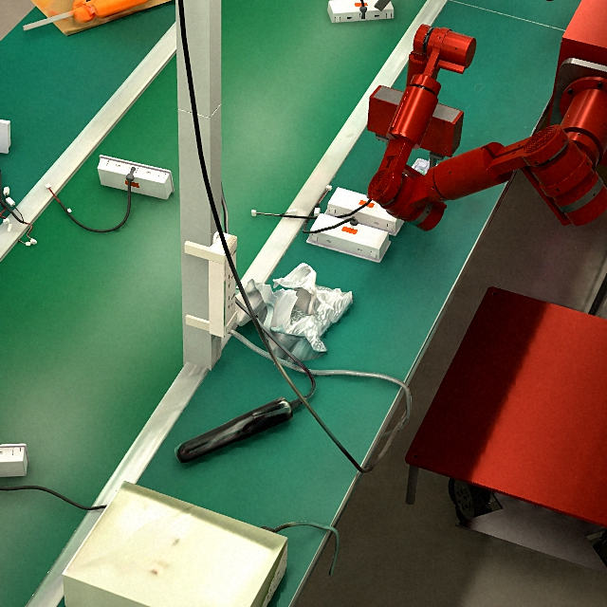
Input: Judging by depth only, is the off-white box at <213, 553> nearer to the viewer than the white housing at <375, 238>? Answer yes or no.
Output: Yes
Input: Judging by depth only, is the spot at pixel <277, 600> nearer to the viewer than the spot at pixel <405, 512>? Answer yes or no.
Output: Yes
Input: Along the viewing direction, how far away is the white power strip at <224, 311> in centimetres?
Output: 255
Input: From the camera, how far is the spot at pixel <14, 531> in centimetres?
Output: 241
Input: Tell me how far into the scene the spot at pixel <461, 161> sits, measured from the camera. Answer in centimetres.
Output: 258
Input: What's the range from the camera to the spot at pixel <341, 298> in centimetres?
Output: 275
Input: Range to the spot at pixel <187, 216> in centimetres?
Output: 246
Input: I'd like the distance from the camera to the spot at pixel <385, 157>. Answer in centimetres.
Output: 273
